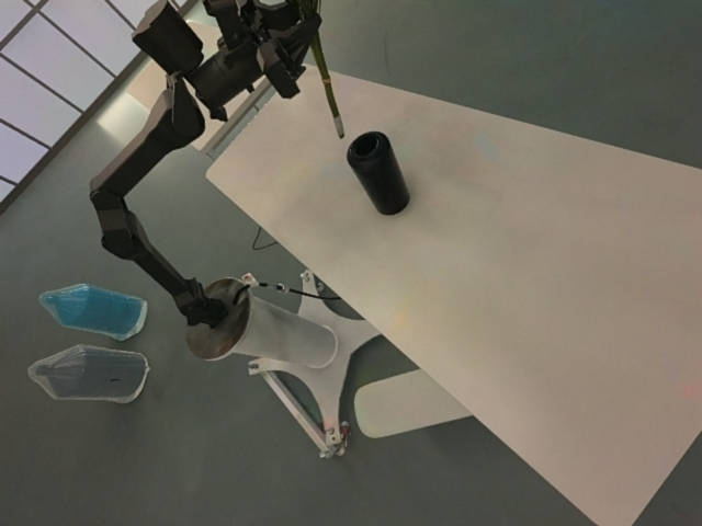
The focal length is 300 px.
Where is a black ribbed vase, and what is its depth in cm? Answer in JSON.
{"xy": [364, 160], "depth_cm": 59.0}
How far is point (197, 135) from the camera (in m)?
0.471
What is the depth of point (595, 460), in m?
0.444
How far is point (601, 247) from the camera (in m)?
0.545
